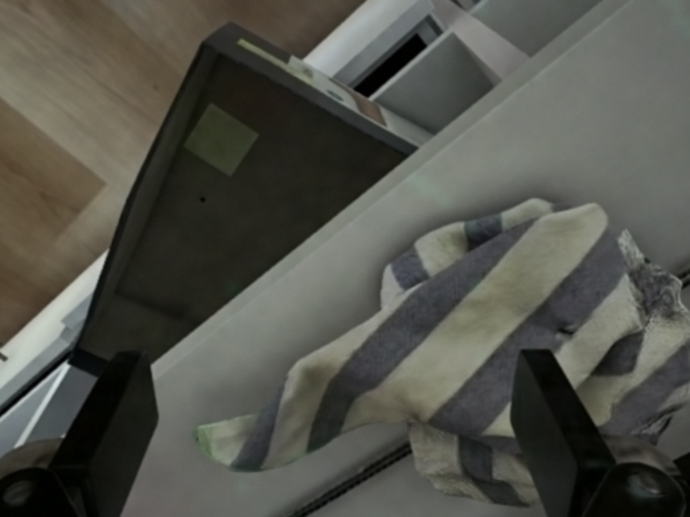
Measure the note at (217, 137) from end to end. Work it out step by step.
True size ≈ 4.9 cm
Opposite edges: (197, 124), (244, 156)
Apparent size = √((244 - 197)² + (156 - 124)²) = 57 px
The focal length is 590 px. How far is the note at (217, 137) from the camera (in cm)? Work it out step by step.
Distance = focal length · true size / apparent size = 590 · 4.9 / 57 = 50.7 cm
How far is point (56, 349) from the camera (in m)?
0.668
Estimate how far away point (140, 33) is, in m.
0.863
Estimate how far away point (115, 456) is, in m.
0.115
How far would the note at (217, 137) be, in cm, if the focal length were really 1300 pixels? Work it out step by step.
Distance = focal length · true size / apparent size = 1300 · 4.9 / 57 = 111.8 cm
